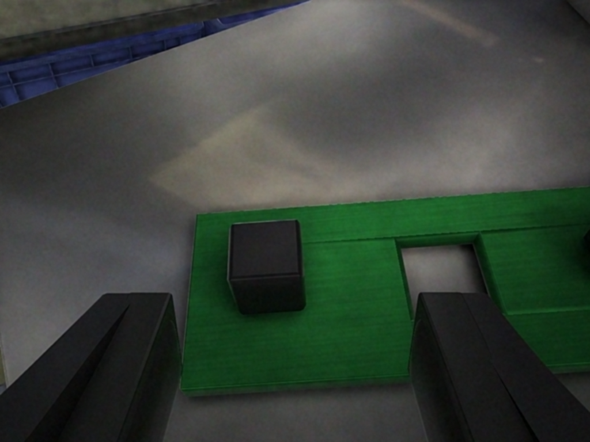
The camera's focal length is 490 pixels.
[request] Estimate how far from the lens the point at x=106, y=264 is. Measure in m.
[reply] 0.181
[request] camera to the point at x=345, y=290 distance pls
Measure in m.
[reply] 0.160
[request] Need the closer of the point at x=472, y=75 and the point at x=0, y=399 to the camera.
[reply] point at x=0, y=399
[request] Find the depth of the point at x=162, y=96. Measure in m.
[reply] 0.236
